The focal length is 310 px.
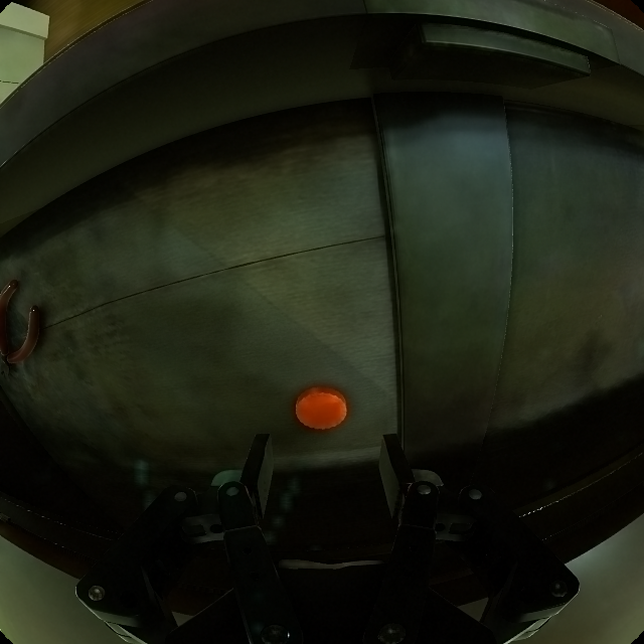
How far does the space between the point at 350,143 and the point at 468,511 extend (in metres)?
0.157

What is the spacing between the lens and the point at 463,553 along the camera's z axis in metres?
0.083

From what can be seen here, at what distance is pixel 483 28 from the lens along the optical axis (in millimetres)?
41

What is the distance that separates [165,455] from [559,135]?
0.364 meters

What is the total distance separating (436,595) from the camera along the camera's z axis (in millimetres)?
55

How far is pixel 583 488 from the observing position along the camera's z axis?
0.118m

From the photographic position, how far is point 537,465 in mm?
249

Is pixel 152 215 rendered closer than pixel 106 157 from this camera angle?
No

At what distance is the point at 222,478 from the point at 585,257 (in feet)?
0.788

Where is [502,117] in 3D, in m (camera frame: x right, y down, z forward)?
(0.088, -0.100, 0.108)

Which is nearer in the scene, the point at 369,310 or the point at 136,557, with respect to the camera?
the point at 136,557

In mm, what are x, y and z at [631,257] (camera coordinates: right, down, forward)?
(234, -49, 145)

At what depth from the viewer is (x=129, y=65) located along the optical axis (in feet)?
0.136

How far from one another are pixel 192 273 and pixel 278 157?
0.074 meters

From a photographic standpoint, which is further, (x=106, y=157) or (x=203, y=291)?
(x=203, y=291)

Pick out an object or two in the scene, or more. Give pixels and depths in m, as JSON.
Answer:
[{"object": "scalloped disc", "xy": [329, 408], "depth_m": 0.186}]

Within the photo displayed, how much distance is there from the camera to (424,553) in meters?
0.063

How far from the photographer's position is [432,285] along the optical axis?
149 mm
